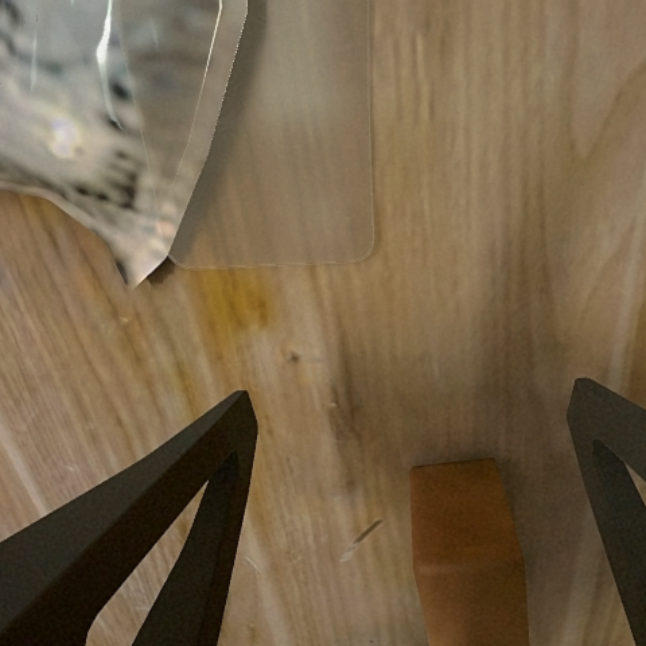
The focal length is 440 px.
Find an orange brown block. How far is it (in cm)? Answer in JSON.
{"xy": [481, 571], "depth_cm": 15.8}
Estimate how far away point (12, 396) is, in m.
0.20
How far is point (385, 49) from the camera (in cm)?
13.8
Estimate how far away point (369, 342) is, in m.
0.18
